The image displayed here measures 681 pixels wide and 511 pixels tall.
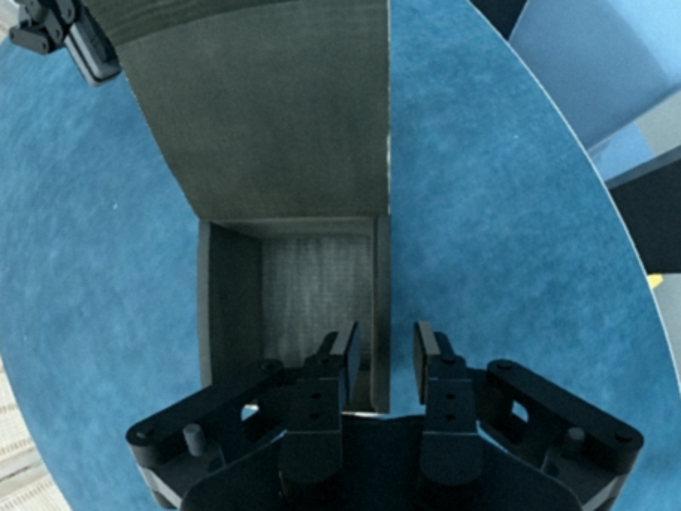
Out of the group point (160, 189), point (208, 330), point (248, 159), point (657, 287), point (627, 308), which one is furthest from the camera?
point (657, 287)

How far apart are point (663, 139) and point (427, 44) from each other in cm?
132.6

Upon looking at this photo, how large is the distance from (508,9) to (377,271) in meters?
0.613

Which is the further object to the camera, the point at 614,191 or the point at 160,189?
the point at 614,191

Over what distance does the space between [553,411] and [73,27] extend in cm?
25.6

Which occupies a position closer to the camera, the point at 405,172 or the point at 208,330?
the point at 208,330

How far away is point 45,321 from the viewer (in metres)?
0.298

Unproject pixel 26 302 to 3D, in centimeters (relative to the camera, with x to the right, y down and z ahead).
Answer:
(-39.7, 5.3, 30.6)

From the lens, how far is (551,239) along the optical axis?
0.236m

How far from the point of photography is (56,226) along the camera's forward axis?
30.3 cm

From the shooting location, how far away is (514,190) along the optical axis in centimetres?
24.2

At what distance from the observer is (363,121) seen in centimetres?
12.4

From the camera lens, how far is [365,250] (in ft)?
0.826

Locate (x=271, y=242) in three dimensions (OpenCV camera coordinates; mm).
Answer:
(-53, -10, 262)

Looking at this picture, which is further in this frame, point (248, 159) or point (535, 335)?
point (535, 335)

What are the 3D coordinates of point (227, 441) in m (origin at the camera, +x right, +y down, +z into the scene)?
(-0.034, 0.054, 0.088)

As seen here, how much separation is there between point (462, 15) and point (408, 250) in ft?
0.767

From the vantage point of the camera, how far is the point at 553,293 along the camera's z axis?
232 millimetres

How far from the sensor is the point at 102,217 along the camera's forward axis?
29.2cm

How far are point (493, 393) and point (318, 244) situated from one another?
7.10 inches

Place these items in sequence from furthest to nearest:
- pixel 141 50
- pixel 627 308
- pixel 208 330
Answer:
pixel 627 308, pixel 208 330, pixel 141 50

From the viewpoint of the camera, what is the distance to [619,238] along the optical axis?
0.226 meters

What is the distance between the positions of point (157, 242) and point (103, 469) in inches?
10.74
